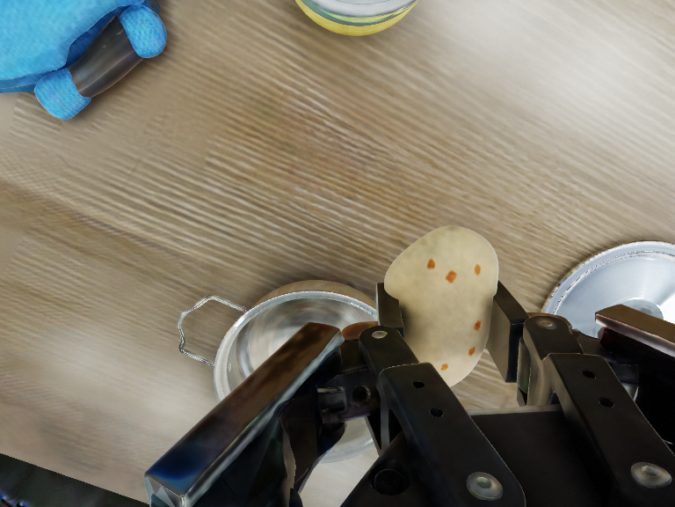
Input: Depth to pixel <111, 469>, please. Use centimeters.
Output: The distance between the camera and pixel <111, 469> comes out to 27.7 cm.
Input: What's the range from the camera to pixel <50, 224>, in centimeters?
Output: The z-distance from the camera to pixel <50, 224> is 22.6 cm.
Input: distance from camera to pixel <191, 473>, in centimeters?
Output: The distance from the camera to pixel <191, 473> is 7.5 cm.
